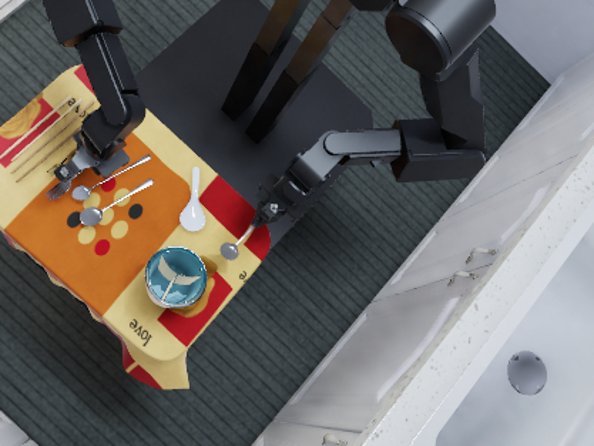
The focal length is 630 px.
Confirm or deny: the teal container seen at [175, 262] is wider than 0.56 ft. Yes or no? no
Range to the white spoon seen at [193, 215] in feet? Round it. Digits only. 5
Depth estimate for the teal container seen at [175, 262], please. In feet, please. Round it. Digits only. 4
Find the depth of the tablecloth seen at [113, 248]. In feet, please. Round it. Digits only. 4
